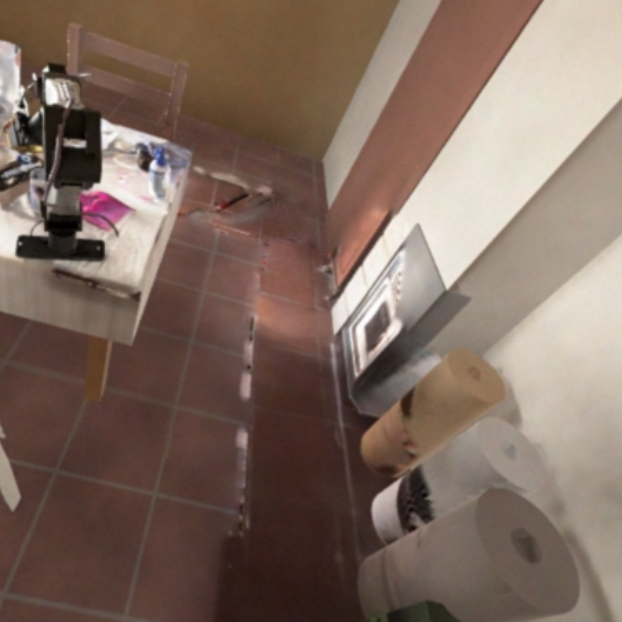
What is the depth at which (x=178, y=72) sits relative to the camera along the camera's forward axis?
147.5 cm

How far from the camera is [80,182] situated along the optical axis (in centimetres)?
63.0

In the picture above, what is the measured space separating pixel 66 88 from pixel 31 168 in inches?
20.03

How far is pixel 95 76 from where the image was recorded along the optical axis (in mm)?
1444

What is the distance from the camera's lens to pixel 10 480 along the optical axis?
38.97 inches

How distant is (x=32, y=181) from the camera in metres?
0.854

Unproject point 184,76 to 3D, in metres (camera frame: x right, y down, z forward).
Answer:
(-0.603, -0.960, 1.490)

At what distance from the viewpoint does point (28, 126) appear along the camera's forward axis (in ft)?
2.517

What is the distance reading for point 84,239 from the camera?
3.026 feet

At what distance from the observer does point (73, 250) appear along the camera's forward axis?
87.5 centimetres

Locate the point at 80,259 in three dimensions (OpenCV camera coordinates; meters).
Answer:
(-0.614, -0.126, 0.889)

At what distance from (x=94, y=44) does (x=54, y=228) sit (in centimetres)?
107.5
